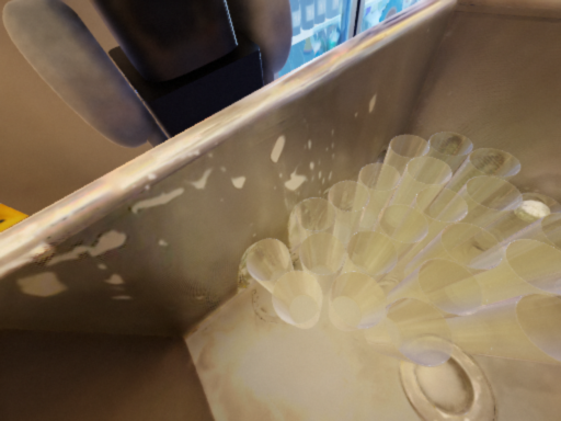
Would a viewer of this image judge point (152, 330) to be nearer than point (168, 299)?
No

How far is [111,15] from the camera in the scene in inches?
6.94

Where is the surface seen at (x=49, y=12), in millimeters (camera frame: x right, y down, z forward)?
(-190, -163, 163)

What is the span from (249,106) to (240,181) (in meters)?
0.08

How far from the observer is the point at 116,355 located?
0.23 metres

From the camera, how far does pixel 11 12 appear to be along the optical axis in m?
0.16

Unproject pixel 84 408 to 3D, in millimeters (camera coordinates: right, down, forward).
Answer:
(-175, 177, 176)

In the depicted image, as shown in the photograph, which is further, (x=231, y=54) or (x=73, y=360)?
(x=231, y=54)

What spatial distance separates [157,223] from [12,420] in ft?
0.52

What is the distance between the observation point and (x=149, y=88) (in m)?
0.22

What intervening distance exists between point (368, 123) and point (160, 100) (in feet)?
0.96

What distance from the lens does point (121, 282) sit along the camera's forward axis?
0.684 ft

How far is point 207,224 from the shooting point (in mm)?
234

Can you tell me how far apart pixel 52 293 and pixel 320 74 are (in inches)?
12.65

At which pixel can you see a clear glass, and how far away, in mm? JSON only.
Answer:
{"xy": [418, 334], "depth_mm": 268}

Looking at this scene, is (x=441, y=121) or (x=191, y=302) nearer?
(x=191, y=302)

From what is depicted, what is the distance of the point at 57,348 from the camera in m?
0.19

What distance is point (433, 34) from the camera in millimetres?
278
